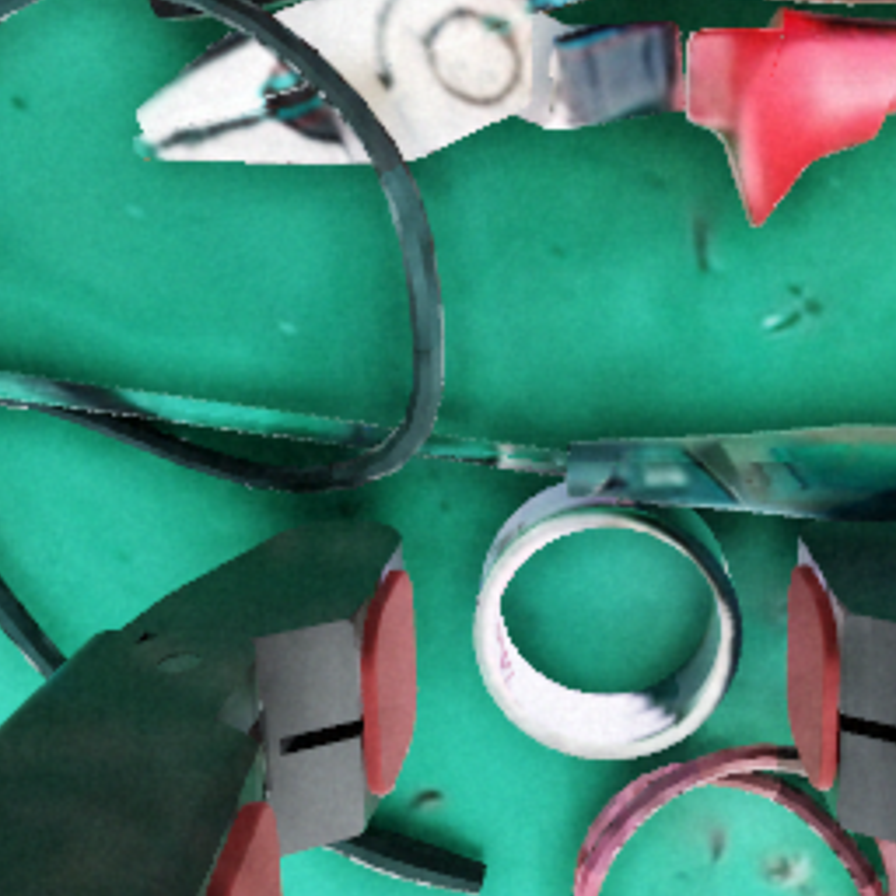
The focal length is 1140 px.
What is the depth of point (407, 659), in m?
0.206
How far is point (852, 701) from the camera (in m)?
0.181
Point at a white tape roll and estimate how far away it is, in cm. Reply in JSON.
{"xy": [572, 712], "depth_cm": 22.6}
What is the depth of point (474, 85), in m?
0.191
